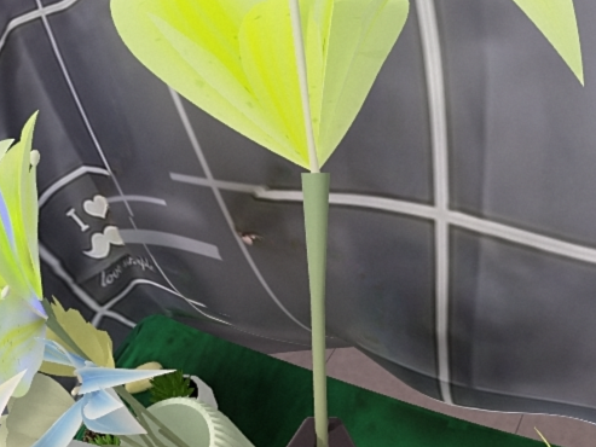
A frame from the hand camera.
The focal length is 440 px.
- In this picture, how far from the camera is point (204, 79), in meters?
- Depth: 0.084 metres.
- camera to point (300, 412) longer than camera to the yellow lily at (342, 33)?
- yes
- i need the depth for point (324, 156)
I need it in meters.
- It's roughly 0.086 metres from the lens.
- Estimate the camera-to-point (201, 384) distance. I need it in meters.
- Around 0.405 metres.
